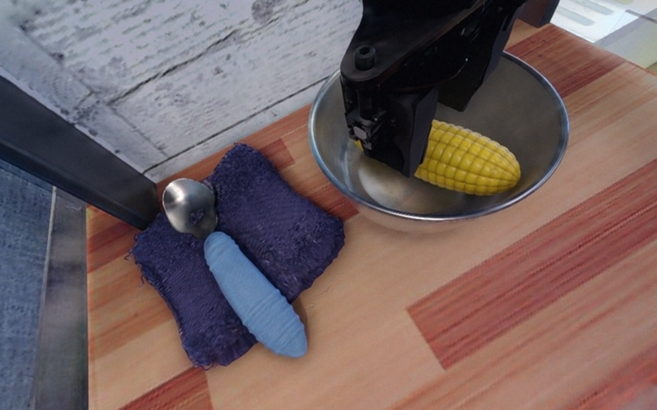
When the point at <111, 232> and the point at <612, 224> are compared by distance to the camera, the closer is the point at <612, 224>.
The yellow corn cob at <453, 147> lies at roughly 12.1cm from the camera.
The spoon at <267, 315> appears at a camera distance of 12.6cm.
The 3D distance between the spoon at <267, 315> and the yellow corn cob at <453, 147> comes to 11.9cm.
Of the point at <511, 320> and the point at <264, 221>, the one in front from the camera's view is the point at <511, 320>.
From the lens, the point at <616, 371> is about 10.7cm away.
Seen from the camera, the point at <84, 164> lies at a depth of 14.1cm.
